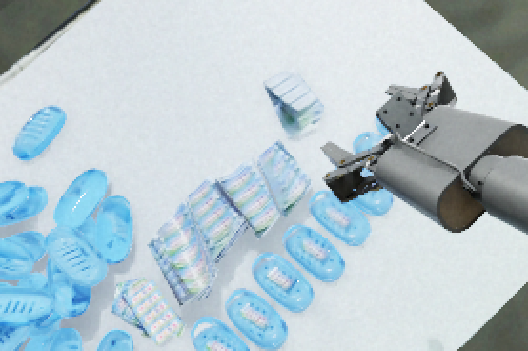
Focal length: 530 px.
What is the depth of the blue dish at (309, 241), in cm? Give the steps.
Actual size ≈ 10.9 cm
Edges: (289, 228), (339, 278)
Size in the image = √((339 − 289)² + (278 − 228)²) = 71 px
Distance = focal length × actual size / size in the image = 530 × 10.9 / 71 = 81.4 cm
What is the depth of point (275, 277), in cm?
81.9
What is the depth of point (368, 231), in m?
0.838
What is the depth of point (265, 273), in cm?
82.2
